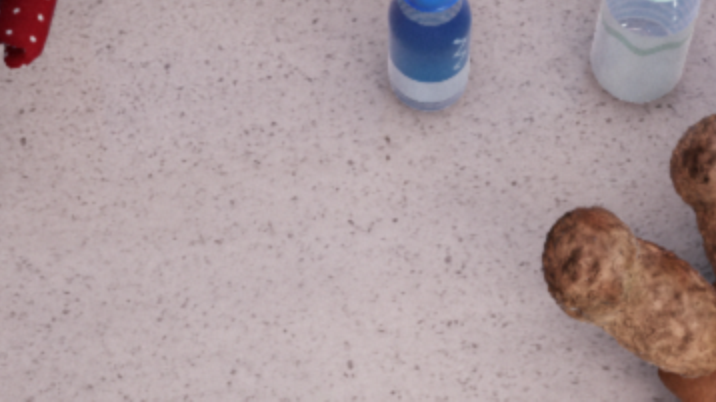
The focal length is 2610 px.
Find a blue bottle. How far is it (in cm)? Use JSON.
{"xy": [427, 59], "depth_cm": 149.6}
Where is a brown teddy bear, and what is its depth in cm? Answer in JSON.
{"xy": [601, 273], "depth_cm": 138.5}
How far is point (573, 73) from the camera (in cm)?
158.8
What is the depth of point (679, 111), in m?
1.581
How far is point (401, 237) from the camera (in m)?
1.520
